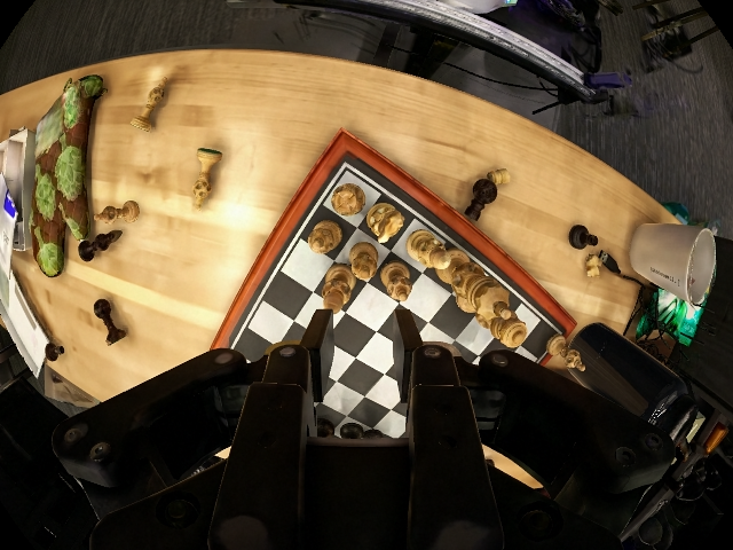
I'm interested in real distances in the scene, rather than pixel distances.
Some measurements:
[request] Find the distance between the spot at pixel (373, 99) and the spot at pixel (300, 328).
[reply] About 25.3 cm.
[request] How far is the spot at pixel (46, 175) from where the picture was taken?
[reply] About 23.9 cm.
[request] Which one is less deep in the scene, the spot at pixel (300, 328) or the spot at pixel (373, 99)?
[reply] The spot at pixel (373, 99).
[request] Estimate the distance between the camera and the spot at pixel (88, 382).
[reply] About 36.4 cm.
